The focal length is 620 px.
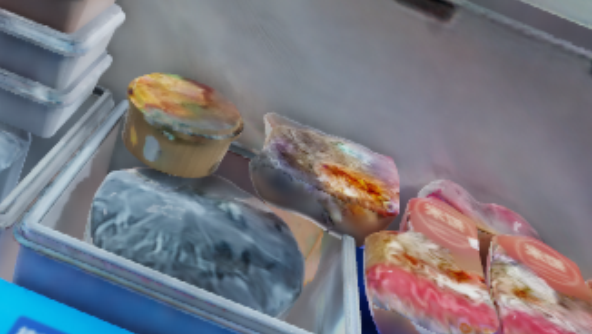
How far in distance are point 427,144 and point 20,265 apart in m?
0.461

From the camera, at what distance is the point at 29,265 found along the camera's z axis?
488mm

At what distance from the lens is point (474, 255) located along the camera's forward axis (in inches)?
25.92

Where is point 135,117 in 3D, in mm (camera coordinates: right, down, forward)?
(-164, -51, 613)

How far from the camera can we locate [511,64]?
2.275 feet

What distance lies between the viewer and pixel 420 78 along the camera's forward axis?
0.704 m

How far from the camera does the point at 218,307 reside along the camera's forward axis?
1.613ft

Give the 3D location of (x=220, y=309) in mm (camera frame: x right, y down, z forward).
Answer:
(-61, 109, 492)

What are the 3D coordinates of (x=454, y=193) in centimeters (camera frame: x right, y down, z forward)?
(17.8, 2.7, 74.4)

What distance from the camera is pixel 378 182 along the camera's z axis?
0.670 meters

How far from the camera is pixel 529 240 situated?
0.732 metres

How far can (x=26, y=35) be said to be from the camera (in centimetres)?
52.6

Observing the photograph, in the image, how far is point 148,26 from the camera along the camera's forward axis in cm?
68.6
